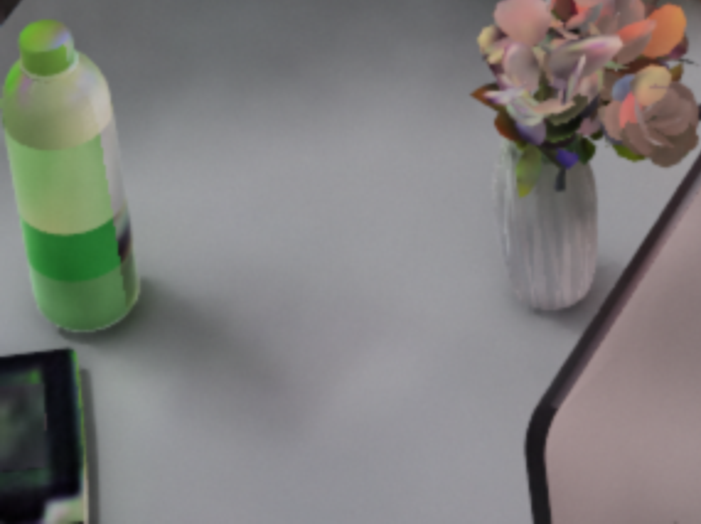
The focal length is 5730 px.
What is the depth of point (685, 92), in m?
3.156
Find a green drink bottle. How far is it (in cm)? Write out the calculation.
Location: (84, 262)
Endpoints: (17, 201), (125, 183)
Size in the image = √((125 − 17)² + (201 − 183)²) = 109 px
Actual size ≈ 6.3 cm
Distance = focal length × actual size / size in the image = 5730 × 6.3 / 109 = 331.2 cm
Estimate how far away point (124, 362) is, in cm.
332.8
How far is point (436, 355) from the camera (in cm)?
332.3
